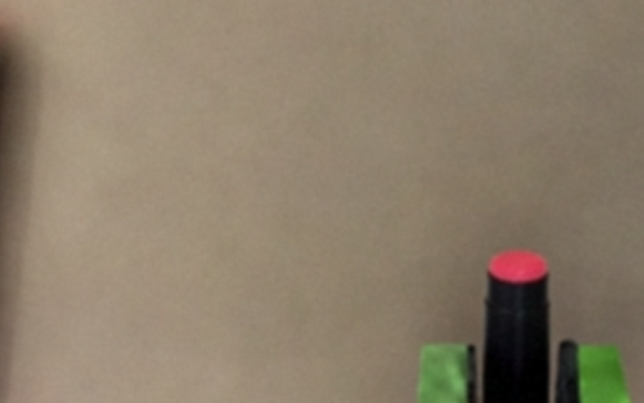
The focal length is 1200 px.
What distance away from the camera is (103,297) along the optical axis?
0.748ft

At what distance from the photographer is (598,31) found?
0.20 m

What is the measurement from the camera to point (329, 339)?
0.23m

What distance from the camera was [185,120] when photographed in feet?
0.71

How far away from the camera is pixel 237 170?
0.22 metres

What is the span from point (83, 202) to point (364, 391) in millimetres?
62

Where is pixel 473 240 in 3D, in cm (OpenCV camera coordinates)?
(2.7, 0.7, 21.6)

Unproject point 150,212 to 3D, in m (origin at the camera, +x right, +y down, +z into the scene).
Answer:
(-0.030, 0.002, 0.222)

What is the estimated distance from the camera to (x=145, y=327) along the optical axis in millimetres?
229

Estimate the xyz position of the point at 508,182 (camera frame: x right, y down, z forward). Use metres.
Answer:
(0.033, -0.003, 0.212)

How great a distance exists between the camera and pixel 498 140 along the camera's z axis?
0.688 feet

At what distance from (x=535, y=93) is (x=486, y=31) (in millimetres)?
14

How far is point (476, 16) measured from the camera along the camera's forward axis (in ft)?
0.67

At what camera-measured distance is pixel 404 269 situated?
0.720ft
